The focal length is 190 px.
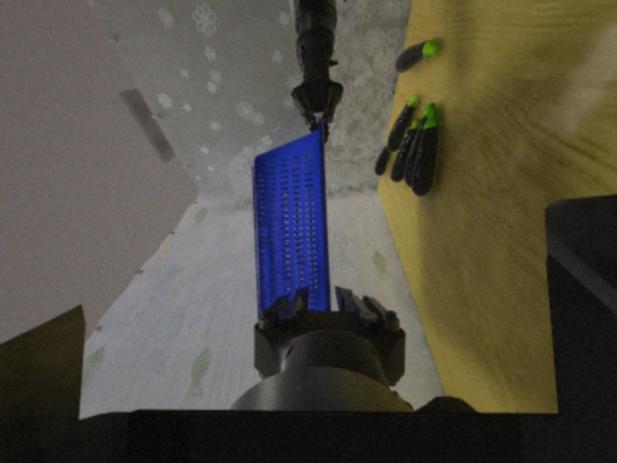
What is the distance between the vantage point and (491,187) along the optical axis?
0.261m

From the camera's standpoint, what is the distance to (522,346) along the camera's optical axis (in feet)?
0.746

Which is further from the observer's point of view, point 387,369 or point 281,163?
point 281,163

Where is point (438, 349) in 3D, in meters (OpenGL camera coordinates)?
(0.278, -0.252, -0.409)

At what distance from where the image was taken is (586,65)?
0.163 meters

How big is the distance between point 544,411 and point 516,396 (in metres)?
0.032

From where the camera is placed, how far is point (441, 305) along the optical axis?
1.277 feet

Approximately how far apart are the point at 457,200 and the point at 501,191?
0.085 metres

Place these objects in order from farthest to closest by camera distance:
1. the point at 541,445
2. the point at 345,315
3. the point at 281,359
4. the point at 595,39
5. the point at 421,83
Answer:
the point at 421,83 → the point at 595,39 → the point at 345,315 → the point at 281,359 → the point at 541,445

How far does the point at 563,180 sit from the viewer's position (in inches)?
7.15

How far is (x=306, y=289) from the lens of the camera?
197mm

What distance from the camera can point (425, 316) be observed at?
0.455m

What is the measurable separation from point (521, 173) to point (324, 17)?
37.3cm

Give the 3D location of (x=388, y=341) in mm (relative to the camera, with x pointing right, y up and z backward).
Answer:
(44, -61, -106)

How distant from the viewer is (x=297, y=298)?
0.495ft

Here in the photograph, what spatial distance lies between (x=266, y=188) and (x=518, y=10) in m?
0.354

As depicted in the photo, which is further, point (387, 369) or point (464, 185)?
point (464, 185)

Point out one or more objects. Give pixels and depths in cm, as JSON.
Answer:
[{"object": "blue plastic basket", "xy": [269, 215], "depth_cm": 25.9}, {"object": "dark purple eggplant", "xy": [383, 164], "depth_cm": 66.5}]
